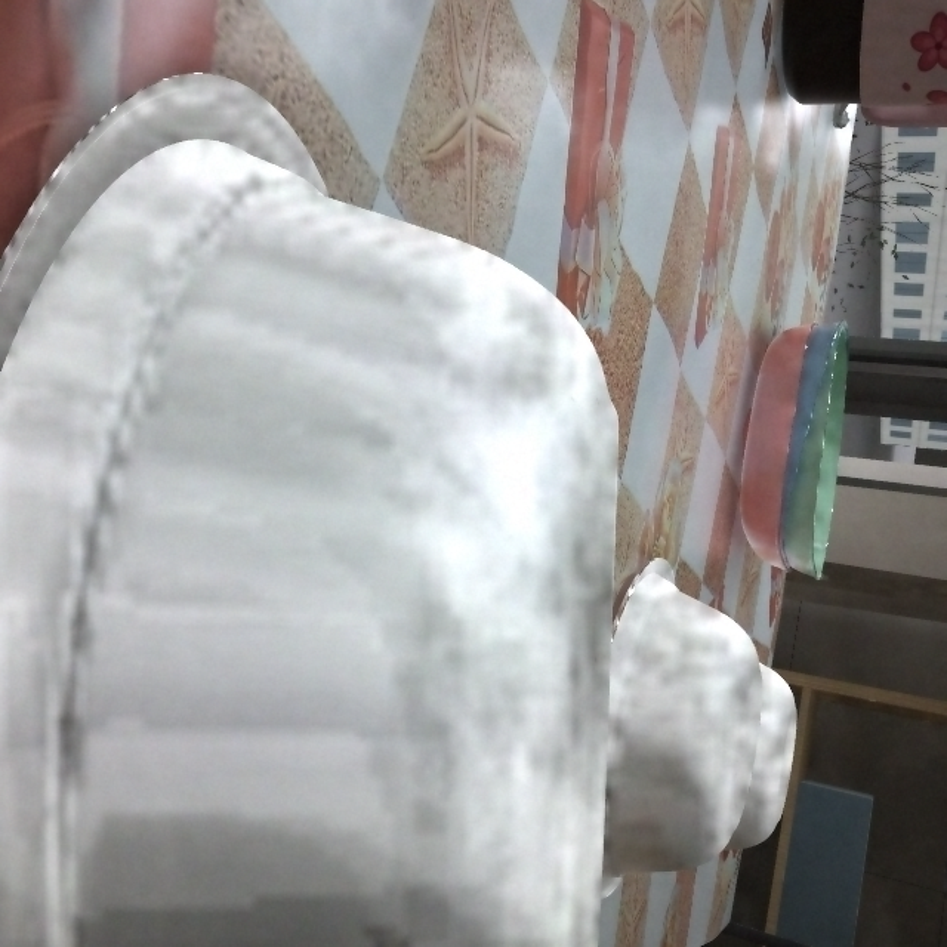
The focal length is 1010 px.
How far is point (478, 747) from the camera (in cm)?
7.9
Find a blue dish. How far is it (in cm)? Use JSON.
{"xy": [813, 369], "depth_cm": 56.0}
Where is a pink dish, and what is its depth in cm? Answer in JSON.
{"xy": [787, 364], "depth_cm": 56.7}
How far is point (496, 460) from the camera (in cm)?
8.6
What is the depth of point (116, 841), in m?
0.073
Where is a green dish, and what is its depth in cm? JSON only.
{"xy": [813, 480], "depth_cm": 54.4}
